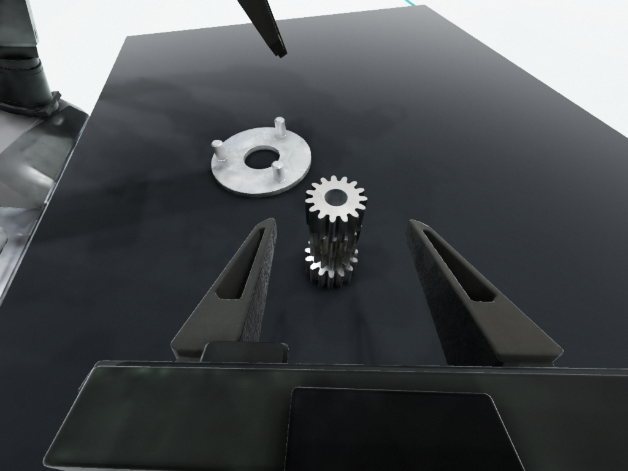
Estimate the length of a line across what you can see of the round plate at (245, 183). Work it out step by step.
True size ≈ 13.6 cm
Edge pixels: (215, 178), (307, 144)
Size in pixels = √((307 − 215)² + (178 − 144)²) = 98 px
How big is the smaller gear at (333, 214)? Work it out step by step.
True size ≈ 4.4 cm
Edge pixels: (330, 243), (338, 180)
Size in pixels = √((338 − 330)² + (243 − 180)²) = 64 px
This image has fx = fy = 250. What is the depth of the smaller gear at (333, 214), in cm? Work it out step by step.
Distance from the camera = focal length × true size ÷ size in pixels = 250 × 4.4 ÷ 64 = 17.2 cm
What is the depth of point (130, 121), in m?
0.41
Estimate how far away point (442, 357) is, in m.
0.21
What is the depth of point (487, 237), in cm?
27.3
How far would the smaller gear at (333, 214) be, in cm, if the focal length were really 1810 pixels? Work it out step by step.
Distance from the camera = focal length × true size ÷ size in pixels = 1810 × 4.4 ÷ 64 = 124.4 cm
